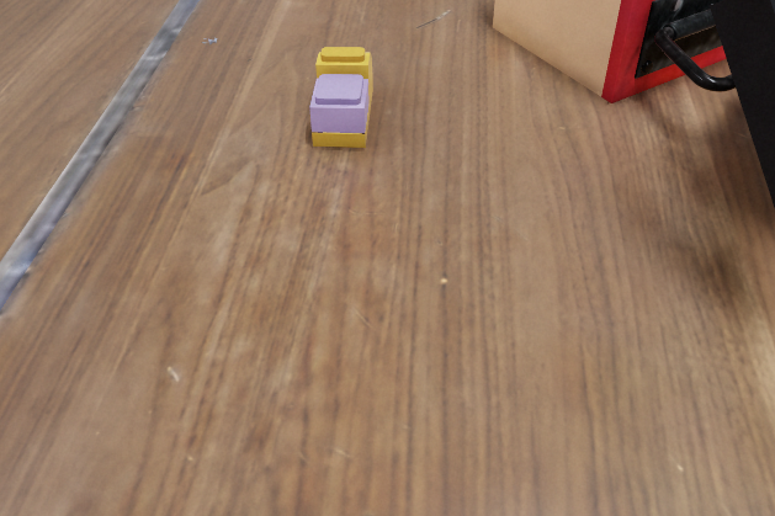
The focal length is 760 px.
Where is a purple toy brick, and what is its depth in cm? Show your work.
Location: (350, 92)
Opposite edges: (338, 73), (338, 132)
Size in pixels = 132 - 73 = 59 px
Actual size ≈ 3.6 cm
Distance from the camera = focal length × actual size / size in pixels = 760 × 3.6 / 59 = 46.4 cm
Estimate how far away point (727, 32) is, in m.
0.29
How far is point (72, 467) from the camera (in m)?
0.30
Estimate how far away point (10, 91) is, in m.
0.53
